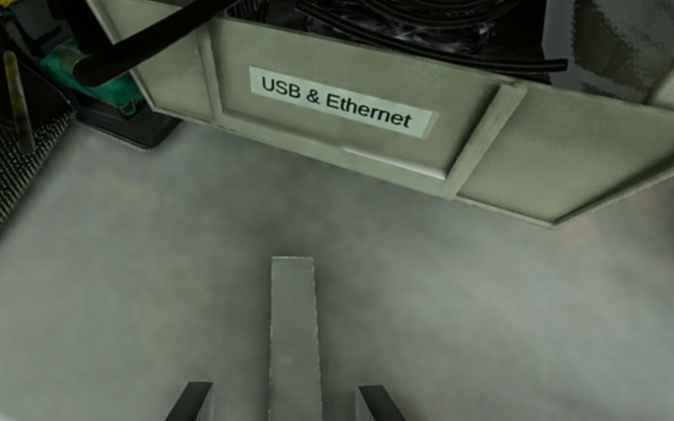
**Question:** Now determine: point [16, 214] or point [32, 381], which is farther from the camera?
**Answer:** Point [16, 214].

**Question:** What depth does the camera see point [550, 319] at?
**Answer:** About 16 centimetres.

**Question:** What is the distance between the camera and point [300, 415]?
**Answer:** About 11 centimetres.

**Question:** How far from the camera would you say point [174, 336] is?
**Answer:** About 13 centimetres.

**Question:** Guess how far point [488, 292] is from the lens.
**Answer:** About 17 centimetres.

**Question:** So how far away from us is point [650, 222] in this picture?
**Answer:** About 20 centimetres.

